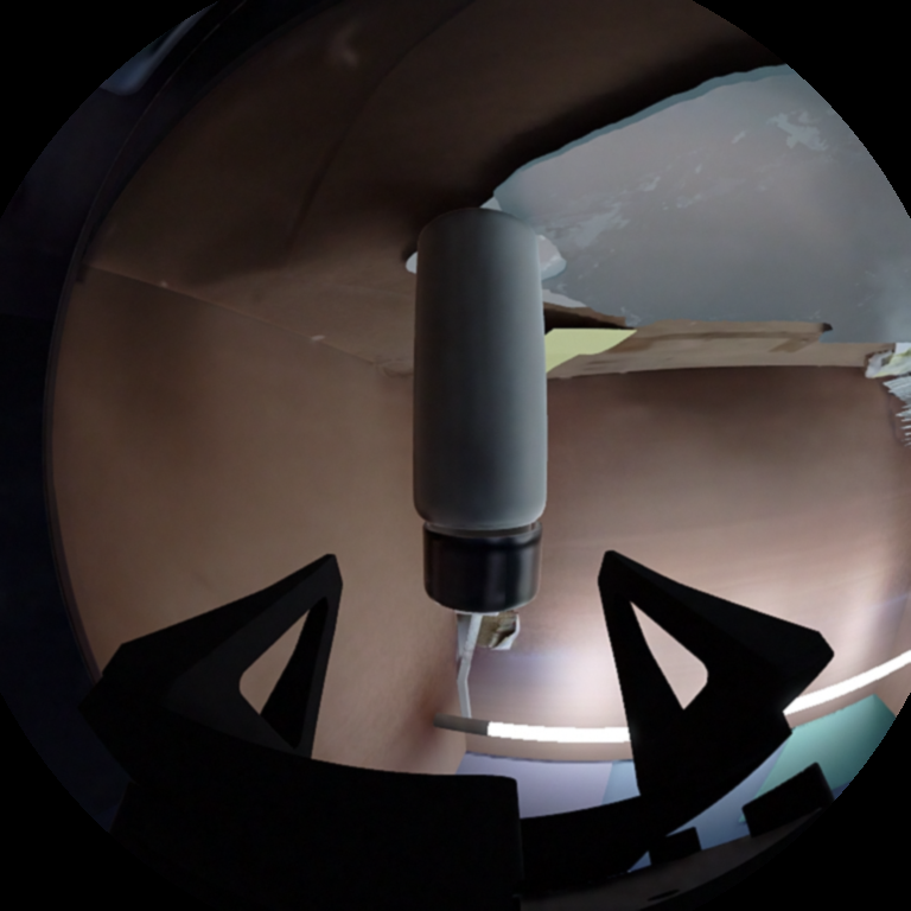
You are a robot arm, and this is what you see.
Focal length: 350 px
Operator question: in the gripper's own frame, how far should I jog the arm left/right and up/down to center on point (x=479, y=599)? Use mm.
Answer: Move the gripper 5 mm to the right and 36 mm down.
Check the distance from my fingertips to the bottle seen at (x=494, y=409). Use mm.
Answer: About 63 mm from the bottle seen at (x=494, y=409).
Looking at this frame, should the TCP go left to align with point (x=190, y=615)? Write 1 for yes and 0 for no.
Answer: 1
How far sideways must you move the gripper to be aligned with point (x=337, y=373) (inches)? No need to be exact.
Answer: Roughly 5 in to the left for point (x=337, y=373).
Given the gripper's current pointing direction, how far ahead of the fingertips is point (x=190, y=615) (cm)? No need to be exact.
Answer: Close to 3 cm.
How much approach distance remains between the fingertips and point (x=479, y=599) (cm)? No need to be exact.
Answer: Estimated 2 cm.
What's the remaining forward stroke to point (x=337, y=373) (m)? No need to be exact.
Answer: Approx. 0.28 m.
